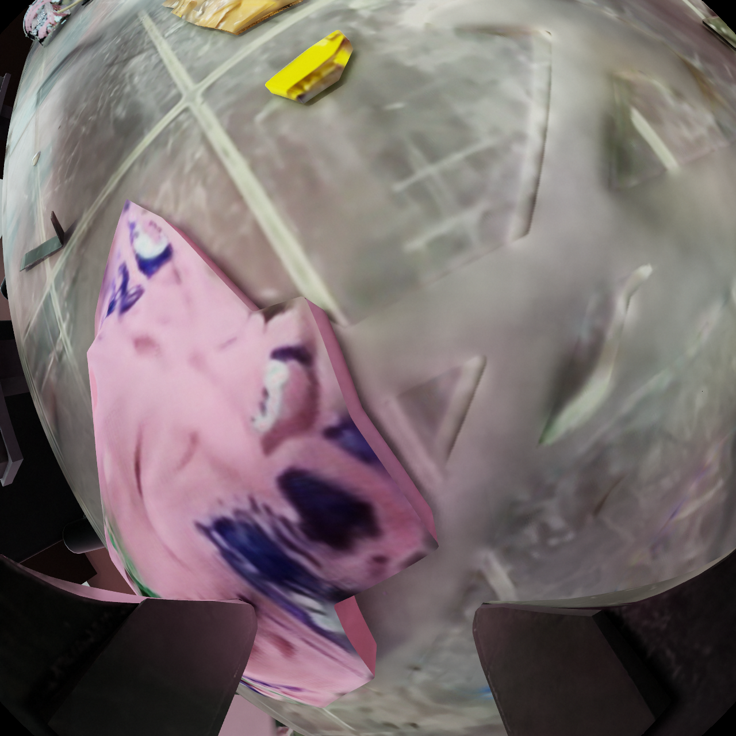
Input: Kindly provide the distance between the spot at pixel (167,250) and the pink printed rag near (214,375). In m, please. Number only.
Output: 0.055
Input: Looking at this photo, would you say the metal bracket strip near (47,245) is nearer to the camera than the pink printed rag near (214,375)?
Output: no
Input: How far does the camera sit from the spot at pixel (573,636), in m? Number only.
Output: 0.033
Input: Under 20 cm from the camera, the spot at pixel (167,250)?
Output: yes
